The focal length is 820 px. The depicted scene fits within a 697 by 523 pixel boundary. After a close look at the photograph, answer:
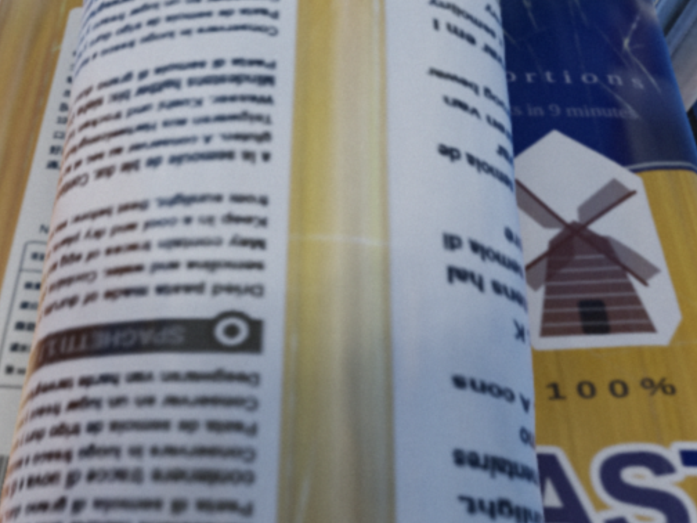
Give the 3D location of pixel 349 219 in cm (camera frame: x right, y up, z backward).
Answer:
(0.0, 0.5, -9.6)

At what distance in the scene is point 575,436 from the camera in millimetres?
145

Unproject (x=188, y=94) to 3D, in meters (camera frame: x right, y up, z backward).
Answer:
(-0.020, 0.021, -0.102)

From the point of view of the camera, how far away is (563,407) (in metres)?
0.148

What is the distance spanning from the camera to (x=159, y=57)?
106 millimetres

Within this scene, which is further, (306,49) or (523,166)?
(523,166)

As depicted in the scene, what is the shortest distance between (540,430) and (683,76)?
1.517 ft

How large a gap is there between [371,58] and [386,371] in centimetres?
4.3

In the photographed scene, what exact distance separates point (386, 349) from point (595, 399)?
0.073 m

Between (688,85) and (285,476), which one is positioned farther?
(688,85)

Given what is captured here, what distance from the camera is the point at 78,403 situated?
86mm

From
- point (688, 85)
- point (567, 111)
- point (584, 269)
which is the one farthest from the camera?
point (688, 85)

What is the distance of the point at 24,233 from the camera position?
0.503 feet

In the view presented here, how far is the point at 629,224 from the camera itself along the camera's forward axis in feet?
0.558

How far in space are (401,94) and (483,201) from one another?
0.057 feet

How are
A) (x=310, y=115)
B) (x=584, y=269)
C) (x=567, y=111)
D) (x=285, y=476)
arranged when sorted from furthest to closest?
(x=567, y=111), (x=584, y=269), (x=310, y=115), (x=285, y=476)

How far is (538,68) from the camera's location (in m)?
0.194

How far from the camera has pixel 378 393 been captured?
0.087 m

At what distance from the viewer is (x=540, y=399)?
149 millimetres

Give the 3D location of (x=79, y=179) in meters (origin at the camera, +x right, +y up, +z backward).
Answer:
(-0.034, 0.010, -0.102)

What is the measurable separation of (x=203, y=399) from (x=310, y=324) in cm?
1.4

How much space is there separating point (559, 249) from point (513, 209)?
0.196 feet

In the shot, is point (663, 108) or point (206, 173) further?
point (663, 108)
